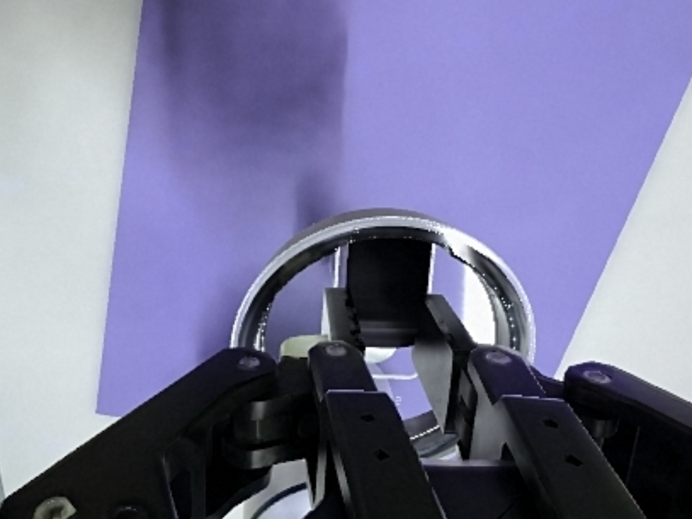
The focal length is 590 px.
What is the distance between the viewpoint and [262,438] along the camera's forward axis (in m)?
0.121

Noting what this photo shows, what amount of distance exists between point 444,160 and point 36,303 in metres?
0.232

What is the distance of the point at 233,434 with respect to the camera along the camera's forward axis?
0.122 metres

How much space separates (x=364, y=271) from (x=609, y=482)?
0.292 feet

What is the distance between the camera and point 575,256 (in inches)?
13.02

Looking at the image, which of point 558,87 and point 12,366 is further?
point 12,366

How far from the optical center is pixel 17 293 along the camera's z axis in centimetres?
30.8

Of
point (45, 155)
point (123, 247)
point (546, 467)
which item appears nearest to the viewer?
point (546, 467)

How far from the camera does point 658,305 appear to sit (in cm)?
35.4

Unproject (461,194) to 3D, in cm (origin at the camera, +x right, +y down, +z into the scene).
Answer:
(5.9, -3.4, 30.7)

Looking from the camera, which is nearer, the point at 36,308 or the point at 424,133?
the point at 424,133

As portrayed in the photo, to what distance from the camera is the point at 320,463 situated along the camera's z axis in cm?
10.7

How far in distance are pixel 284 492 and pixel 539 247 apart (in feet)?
0.596

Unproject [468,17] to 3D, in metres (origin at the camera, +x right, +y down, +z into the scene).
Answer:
(0.056, -0.111, 0.269)

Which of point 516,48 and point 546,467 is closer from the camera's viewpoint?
point 546,467

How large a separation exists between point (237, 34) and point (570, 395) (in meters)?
0.209

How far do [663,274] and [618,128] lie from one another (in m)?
0.095

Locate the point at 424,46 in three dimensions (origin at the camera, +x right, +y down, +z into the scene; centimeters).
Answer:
(3.6, -10.0, 27.2)

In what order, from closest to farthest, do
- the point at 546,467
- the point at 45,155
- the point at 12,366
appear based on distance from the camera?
the point at 546,467
the point at 45,155
the point at 12,366

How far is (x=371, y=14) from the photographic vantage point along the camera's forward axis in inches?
10.35

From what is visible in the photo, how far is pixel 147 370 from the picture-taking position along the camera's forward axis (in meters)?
0.335

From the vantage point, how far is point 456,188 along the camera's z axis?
0.305 meters

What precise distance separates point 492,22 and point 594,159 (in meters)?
0.089
